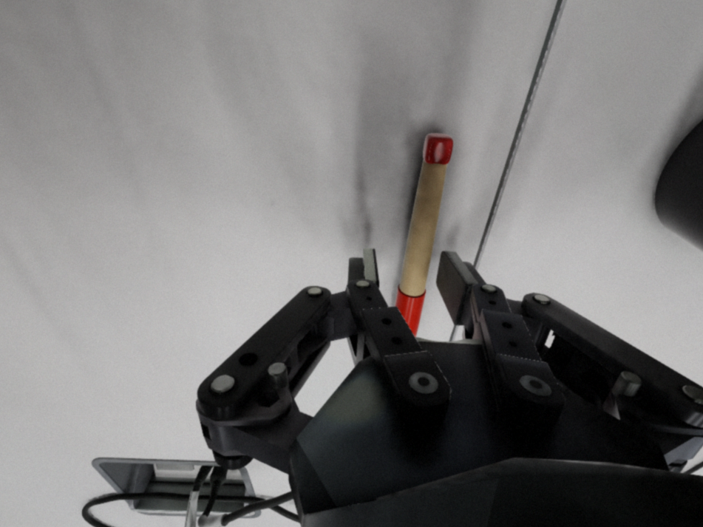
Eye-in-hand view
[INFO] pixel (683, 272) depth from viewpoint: 0.182 meters
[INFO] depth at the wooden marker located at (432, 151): 0.136 meters
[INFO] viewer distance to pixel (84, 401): 0.278 meters
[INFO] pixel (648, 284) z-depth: 0.188 meters
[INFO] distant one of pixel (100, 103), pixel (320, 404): Pixel (320, 404)
